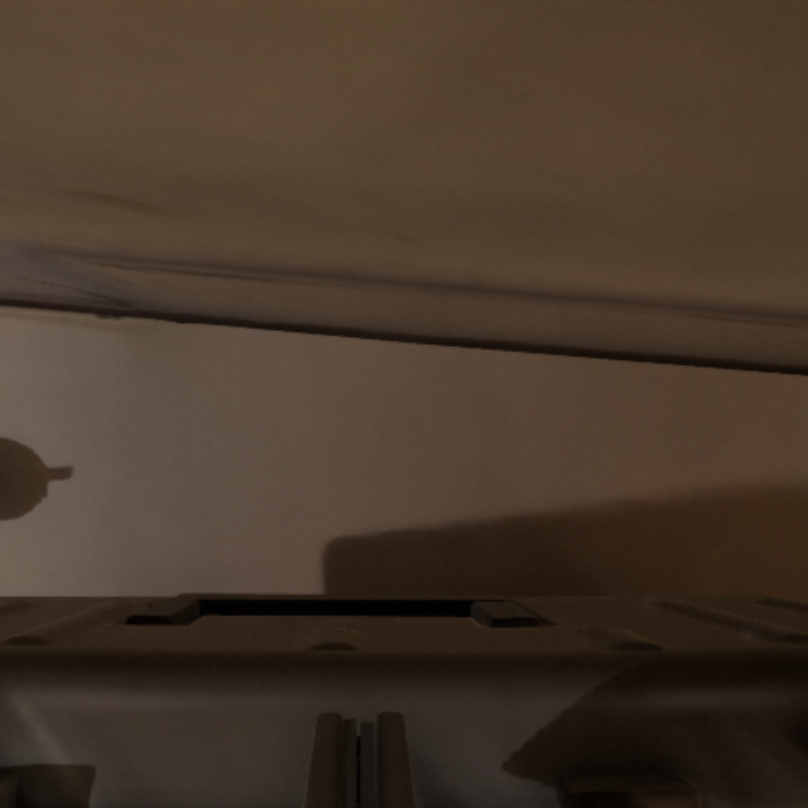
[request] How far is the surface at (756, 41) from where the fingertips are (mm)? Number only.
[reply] 113
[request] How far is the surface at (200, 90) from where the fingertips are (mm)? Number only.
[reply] 106
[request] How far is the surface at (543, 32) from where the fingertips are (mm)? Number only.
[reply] 107
